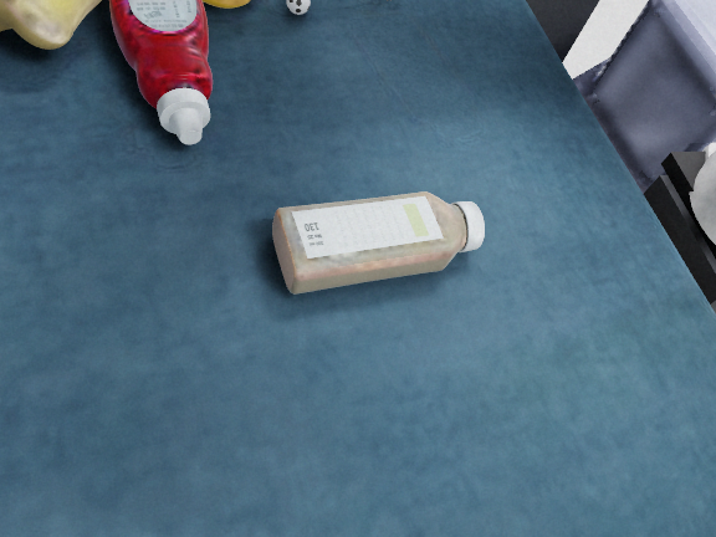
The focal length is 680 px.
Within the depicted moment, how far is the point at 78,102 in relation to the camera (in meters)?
0.564

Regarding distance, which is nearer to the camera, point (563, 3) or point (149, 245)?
point (149, 245)

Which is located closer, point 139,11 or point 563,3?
point 139,11

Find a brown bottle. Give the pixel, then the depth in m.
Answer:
(322, 255), 0.489 m

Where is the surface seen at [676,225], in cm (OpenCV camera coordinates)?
(32.2, -4.3, 67.0)

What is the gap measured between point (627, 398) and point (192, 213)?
0.371m

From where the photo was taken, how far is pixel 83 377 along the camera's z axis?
1.468 ft

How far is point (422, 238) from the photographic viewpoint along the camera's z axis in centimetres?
51.7

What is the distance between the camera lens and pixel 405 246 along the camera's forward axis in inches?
20.13

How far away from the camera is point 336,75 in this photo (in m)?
0.651

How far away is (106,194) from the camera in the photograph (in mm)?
524

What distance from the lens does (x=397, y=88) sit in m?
0.660

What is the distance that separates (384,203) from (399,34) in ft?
0.864

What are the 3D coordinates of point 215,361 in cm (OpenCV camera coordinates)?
(-9.7, 6.3, 47.2)

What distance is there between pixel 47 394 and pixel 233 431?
116 mm

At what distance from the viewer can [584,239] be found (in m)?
0.611

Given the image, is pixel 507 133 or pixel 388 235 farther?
pixel 507 133

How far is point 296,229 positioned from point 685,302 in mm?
359
